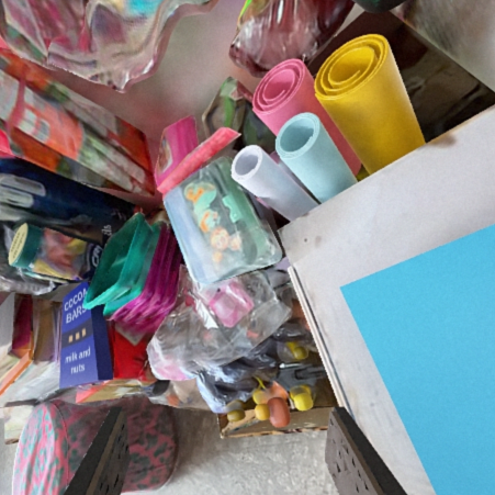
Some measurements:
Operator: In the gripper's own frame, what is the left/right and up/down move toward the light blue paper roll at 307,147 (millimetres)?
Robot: right by 82 millimetres / up by 138 millimetres
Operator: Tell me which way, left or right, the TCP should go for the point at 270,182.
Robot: right
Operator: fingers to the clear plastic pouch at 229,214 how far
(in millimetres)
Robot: approximately 259 millimetres
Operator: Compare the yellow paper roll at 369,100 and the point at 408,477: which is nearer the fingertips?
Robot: the point at 408,477
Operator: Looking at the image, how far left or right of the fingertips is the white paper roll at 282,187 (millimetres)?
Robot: right by 76 millimetres
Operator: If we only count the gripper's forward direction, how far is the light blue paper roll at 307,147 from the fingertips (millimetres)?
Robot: approximately 174 millimetres
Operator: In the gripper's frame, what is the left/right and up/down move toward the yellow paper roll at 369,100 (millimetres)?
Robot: right by 138 millimetres / up by 180 millimetres
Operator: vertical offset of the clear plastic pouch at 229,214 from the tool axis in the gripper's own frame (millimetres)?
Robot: up by 73 millimetres
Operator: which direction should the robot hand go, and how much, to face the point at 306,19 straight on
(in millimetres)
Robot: right by 101 millimetres / up by 290 millimetres
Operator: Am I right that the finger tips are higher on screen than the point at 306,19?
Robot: no
